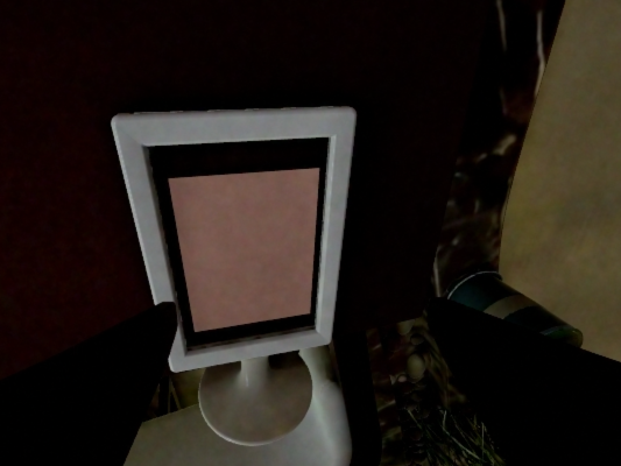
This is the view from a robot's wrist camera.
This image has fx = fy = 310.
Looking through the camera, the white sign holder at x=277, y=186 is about 170 mm away.
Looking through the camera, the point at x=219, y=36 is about 132 mm away.
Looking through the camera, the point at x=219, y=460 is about 467 mm away.
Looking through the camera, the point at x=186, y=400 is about 1355 mm away.
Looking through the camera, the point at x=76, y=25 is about 113 mm away.
